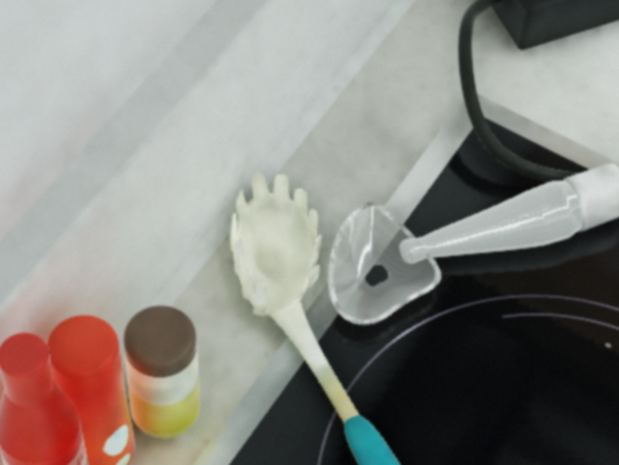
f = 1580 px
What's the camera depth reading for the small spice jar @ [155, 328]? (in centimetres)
54.4

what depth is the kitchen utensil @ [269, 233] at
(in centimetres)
63.0

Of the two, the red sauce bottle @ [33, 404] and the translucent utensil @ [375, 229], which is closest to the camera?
red sauce bottle

